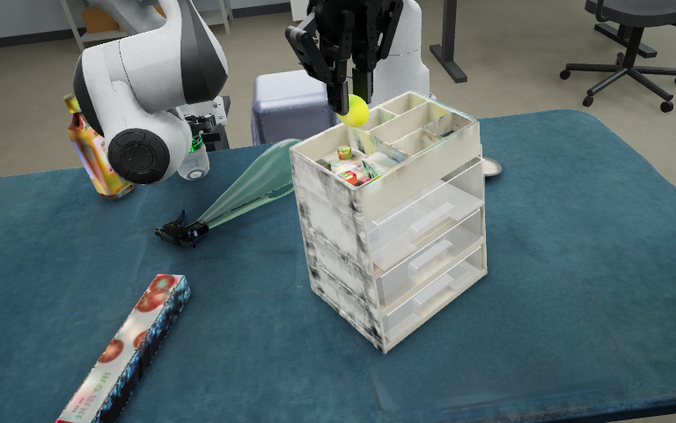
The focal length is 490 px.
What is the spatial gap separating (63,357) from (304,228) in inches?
14.82

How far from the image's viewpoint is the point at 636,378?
0.581m

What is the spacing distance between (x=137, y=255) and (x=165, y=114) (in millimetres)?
276

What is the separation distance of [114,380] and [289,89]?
0.848m

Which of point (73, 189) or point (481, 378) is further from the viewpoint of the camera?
point (73, 189)

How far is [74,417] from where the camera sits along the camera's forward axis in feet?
1.833

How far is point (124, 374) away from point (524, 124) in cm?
90.1

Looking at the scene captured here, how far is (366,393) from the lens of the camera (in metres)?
0.595

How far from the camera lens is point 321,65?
18.25 inches

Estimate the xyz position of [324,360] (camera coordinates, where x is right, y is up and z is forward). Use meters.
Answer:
(-0.018, -0.192, 0.637)

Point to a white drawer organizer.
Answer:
[358, 265]

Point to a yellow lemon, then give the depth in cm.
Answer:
(360, 112), 51.6 cm

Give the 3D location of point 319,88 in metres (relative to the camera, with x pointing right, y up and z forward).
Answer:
(-0.048, 0.309, 1.242)

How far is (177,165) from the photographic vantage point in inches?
24.64

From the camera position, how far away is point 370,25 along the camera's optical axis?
474 mm

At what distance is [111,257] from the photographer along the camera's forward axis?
0.835 metres

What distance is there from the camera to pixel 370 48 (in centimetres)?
48.8

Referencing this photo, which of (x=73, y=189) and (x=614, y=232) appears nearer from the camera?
(x=614, y=232)

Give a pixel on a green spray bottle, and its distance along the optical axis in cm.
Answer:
(263, 173), 87.5 cm

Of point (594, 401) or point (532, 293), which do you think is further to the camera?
point (532, 293)
